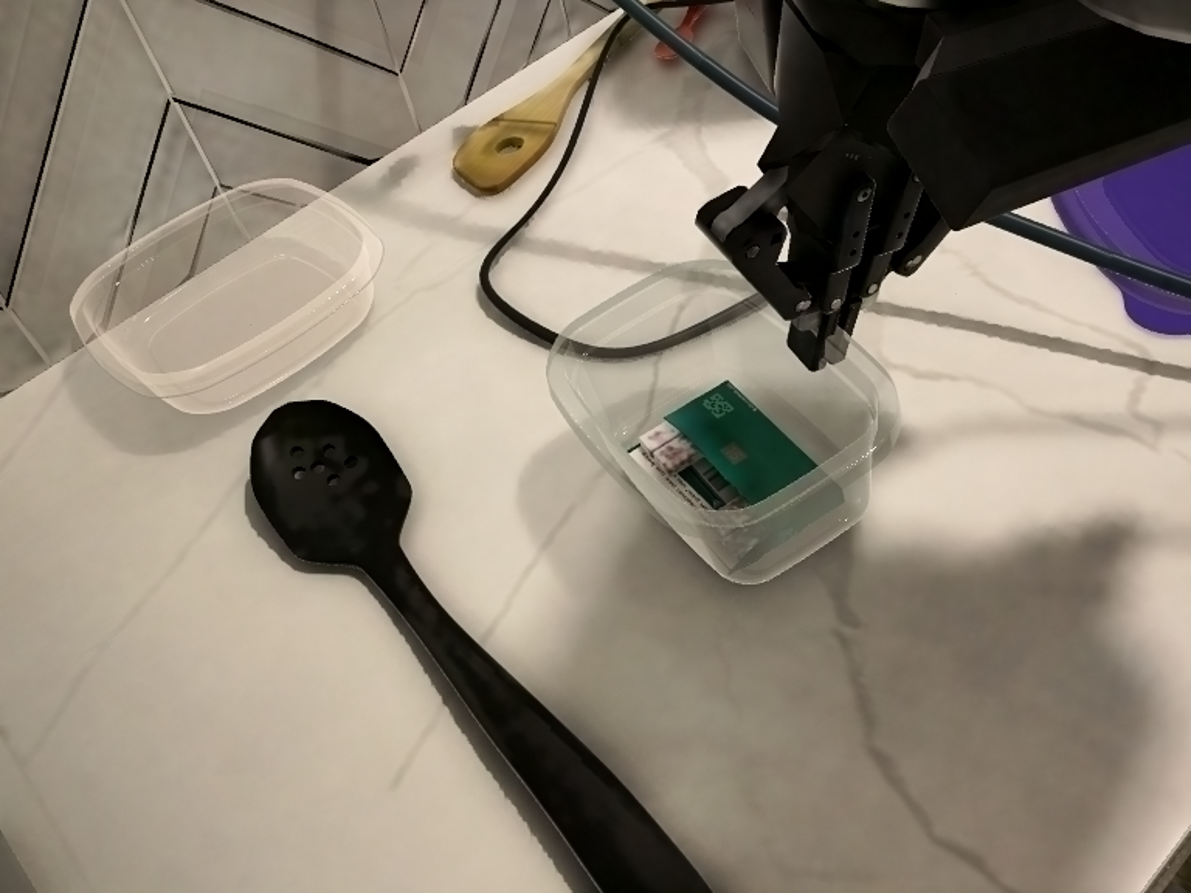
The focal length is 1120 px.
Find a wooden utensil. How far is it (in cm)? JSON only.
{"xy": [507, 129], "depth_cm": 77.0}
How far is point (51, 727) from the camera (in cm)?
50.3
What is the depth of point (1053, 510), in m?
0.470
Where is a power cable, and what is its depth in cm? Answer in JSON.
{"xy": [1059, 242], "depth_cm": 50.7}
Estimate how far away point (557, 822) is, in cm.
40.3
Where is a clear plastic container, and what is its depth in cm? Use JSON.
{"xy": [270, 239], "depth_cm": 73.7}
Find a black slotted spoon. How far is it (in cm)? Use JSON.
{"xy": [331, 526], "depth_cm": 54.7}
